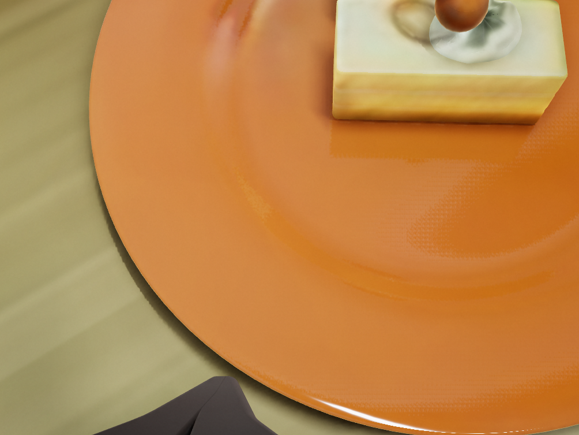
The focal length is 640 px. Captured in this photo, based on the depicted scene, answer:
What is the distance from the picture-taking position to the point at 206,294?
0.577ft

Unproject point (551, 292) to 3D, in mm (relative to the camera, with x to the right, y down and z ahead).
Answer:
(73, 21, 179)

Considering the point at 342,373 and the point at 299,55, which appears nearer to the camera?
the point at 342,373

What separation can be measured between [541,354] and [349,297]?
5.3 cm

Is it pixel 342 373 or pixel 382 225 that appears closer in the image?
pixel 342 373

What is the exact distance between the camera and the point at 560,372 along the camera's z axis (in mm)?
166

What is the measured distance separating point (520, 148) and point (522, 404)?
0.08 meters

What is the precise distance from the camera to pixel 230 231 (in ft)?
0.61

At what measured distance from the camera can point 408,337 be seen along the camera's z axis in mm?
173

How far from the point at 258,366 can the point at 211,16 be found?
0.12 m

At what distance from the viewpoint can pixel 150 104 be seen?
0.20 meters

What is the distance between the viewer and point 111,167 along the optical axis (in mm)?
190

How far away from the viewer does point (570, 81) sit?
0.21 metres

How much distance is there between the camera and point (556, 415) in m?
0.16

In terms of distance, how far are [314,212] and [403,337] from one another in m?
0.05

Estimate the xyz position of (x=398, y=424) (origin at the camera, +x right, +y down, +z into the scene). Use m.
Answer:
(0.028, 0.052, 0.161)

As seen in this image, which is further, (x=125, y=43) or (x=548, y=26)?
(x=125, y=43)
